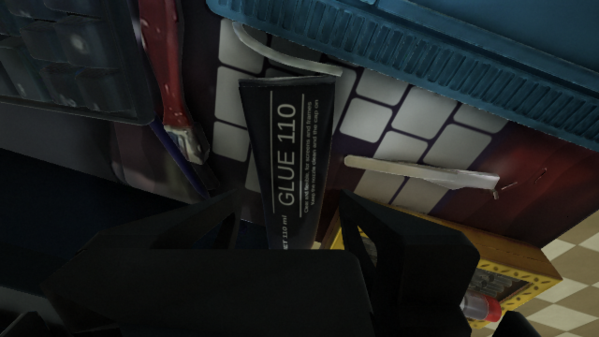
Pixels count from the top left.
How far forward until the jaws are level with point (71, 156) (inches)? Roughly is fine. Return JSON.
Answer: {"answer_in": 3}
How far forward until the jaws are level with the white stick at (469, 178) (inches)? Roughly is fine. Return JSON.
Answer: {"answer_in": 1}
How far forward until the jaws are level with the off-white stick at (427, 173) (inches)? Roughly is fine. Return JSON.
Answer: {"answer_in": 1}
